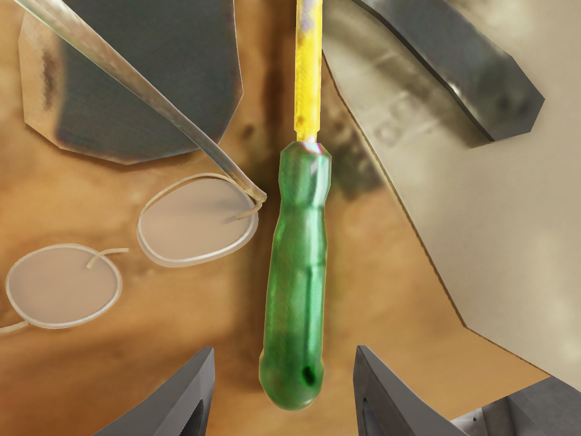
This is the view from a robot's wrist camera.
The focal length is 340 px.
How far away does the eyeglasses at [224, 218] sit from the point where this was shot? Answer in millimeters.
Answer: The camera is 156 millimeters from the eyeglasses at [224, 218].
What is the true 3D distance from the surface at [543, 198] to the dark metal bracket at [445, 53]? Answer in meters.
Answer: About 0.082 meters apart.
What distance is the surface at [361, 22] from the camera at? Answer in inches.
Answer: It's 5.9 inches away.
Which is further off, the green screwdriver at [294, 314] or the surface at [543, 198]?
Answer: That's the surface at [543, 198].
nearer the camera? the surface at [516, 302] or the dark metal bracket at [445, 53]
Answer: The dark metal bracket at [445, 53] is closer to the camera.
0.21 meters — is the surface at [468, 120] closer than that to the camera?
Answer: Yes
